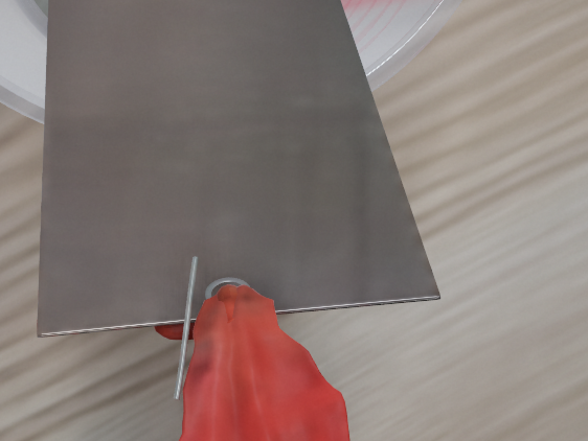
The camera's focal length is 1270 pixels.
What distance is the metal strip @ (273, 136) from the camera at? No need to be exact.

6 in

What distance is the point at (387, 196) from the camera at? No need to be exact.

6 in

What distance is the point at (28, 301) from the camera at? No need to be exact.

10 in

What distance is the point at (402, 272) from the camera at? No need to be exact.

6 in

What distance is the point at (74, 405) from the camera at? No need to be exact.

10 in

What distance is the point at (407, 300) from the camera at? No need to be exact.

5 in

